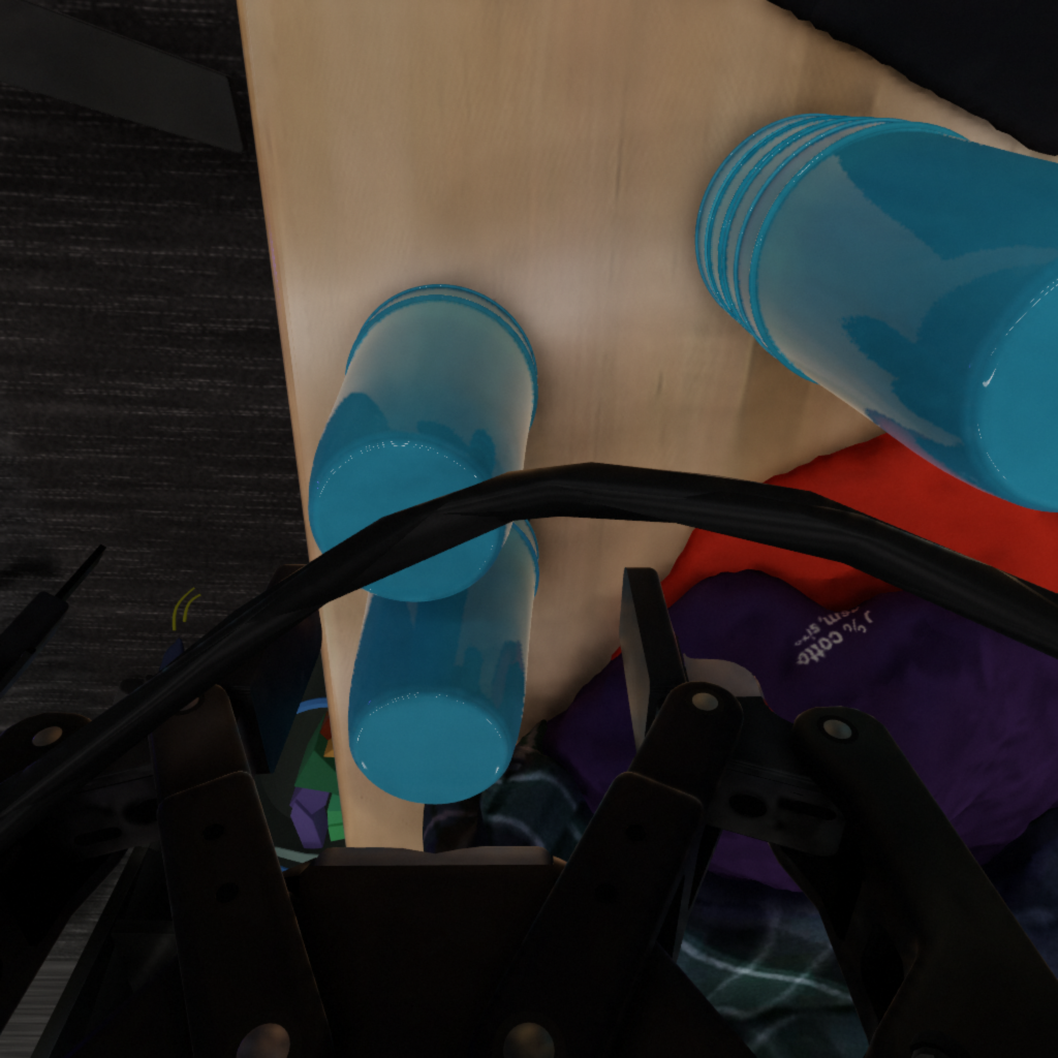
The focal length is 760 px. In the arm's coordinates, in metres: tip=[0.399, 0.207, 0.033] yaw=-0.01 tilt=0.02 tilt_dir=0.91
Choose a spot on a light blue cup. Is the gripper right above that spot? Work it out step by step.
Light blue cup: at (715, 184)
Spot straight below the gripper: (479, 513)
Gap right in the picture: about 0.078 m
Gap up in the picture: about 0.069 m
Picture right, in the arm's axes = (cos(yaw), sin(yaw)) = (cos(-0.01), sin(-0.01)) = (1.000, -0.010)
Picture up, in the arm's axes = (-sin(yaw), cos(yaw)) = (0.010, 1.000)
Move = gap right * picture right + gap up * picture up = 0.078 * (1.000, -0.010) + 0.069 * (0.010, 1.000) = (0.079, 0.068) m
New position = tip + move = (0.399, 0.207) + (0.079, 0.068) = (0.478, 0.275) m
Distance to move = sqrt(0.079^2 + 0.068^2) = 0.104 m
Lined up (within 0.02 m)? 0.104 >= 0.02, so no
